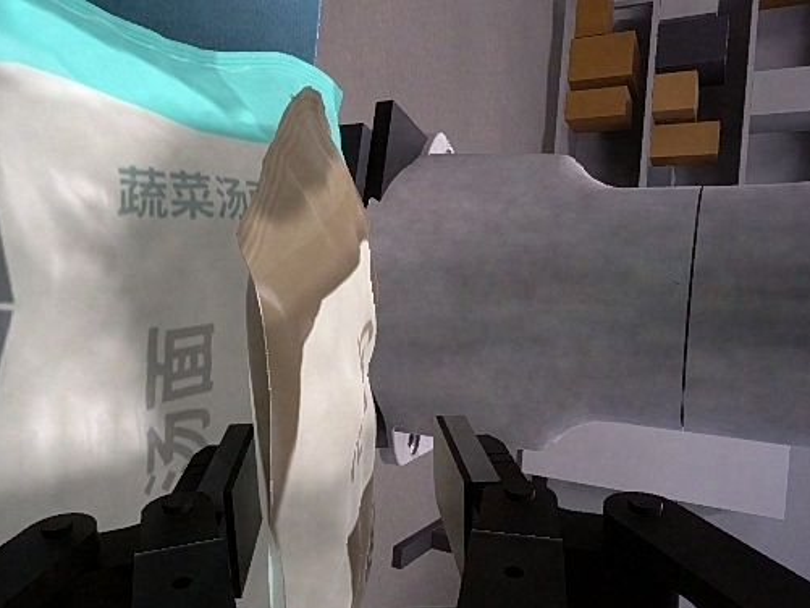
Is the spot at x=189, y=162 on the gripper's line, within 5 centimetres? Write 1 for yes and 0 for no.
0
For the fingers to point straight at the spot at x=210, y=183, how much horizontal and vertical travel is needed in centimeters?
left by 3.4 and up by 6.4
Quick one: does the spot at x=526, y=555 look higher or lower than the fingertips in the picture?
lower
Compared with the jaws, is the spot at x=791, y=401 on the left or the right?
right
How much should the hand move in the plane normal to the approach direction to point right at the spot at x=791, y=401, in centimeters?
right by 16.5 and down by 1.7
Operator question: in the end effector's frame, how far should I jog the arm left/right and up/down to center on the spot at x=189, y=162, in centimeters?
left by 3.8 and up by 6.8
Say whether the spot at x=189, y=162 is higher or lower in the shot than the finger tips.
higher
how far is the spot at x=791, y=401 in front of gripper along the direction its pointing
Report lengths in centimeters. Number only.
9.5
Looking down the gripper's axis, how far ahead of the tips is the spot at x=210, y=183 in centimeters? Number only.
2.3
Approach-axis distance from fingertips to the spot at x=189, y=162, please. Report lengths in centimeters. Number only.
1.9
